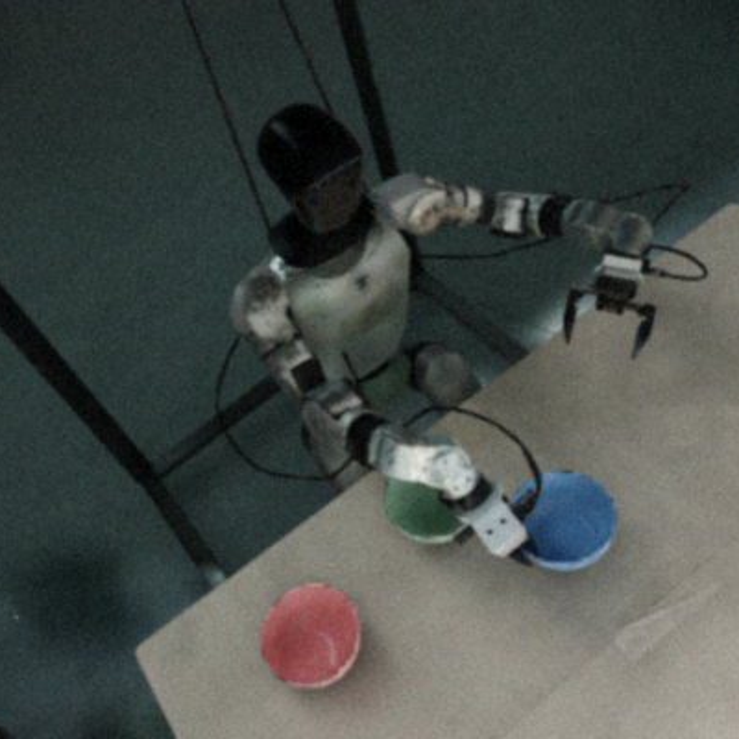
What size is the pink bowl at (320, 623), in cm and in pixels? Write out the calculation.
Physical size ≈ 12.8 cm
Edges: (310, 583), (310, 686)
Apparent size = 686 - 583 = 103 px
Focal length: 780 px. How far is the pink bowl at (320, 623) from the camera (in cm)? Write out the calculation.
Distance = focal length × physical size / apparent size = 780 × 12.8 / 103 = 96.9 cm
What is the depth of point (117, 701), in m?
1.92
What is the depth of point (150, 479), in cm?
215.8
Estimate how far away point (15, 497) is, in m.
2.44
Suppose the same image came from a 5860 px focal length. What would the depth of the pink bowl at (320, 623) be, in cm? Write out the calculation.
Distance = focal length × physical size / apparent size = 5860 × 12.8 / 103 = 728.2 cm
